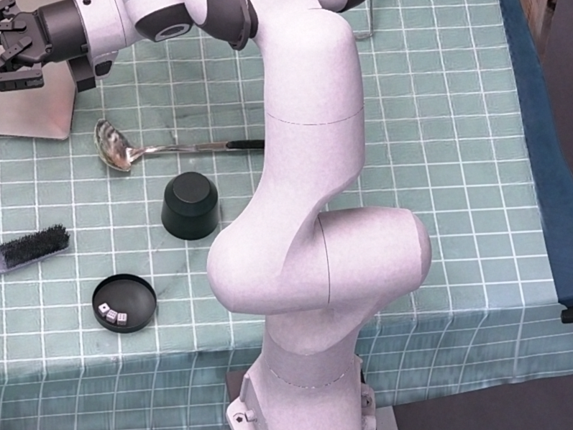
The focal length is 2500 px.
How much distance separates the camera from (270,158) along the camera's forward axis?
2756 mm

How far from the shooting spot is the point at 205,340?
10.425 feet

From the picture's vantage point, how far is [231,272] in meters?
2.78

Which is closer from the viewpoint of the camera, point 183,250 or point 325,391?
point 325,391

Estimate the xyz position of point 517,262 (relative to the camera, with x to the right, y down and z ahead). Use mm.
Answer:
(302, 62, 3274)

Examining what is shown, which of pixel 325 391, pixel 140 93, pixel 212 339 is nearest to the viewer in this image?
pixel 325 391

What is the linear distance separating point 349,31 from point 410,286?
314 mm

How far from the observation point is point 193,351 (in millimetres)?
3170

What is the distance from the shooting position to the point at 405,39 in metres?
3.47

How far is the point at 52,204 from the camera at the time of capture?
10.764 ft

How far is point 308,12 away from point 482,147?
2.365 feet

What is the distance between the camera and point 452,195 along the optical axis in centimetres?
332.7

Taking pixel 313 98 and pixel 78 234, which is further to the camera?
pixel 78 234

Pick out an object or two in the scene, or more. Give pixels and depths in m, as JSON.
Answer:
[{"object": "brush", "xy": [49, 244], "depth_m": 3.215}, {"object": "black round tray", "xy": [141, 295], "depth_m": 3.206}, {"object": "silver ladle", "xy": [104, 145], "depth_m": 3.321}, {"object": "black dice cup", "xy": [186, 213], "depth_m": 3.221}]

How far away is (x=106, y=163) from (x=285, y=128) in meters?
0.61

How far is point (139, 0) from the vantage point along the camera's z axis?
3.09 metres

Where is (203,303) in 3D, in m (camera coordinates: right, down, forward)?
(-0.106, 0.114, 3.208)

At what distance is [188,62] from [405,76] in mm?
299
